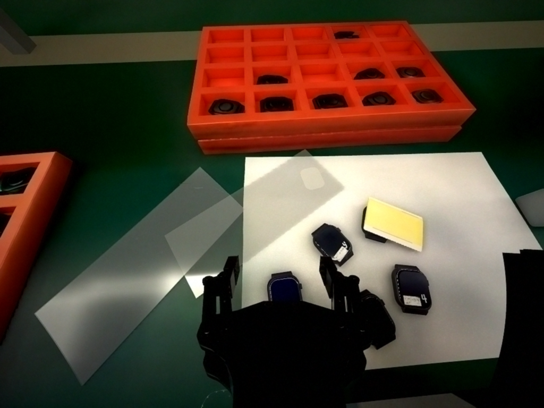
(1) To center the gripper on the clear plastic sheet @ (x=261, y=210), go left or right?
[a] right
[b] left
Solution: b
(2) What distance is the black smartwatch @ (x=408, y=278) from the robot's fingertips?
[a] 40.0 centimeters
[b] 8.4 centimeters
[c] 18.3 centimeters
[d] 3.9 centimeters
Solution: c
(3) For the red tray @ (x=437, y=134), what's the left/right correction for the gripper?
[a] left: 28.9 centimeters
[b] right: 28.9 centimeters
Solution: b
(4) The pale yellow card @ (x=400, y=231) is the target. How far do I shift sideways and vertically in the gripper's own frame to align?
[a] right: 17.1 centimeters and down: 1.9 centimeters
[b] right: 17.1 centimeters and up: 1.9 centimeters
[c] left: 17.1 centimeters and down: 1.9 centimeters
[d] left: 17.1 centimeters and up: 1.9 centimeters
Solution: a
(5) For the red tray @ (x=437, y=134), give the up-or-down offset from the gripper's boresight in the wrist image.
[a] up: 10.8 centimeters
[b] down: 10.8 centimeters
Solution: a
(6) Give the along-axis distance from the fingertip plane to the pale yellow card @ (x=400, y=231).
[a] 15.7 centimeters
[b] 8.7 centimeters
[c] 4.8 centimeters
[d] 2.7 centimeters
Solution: b
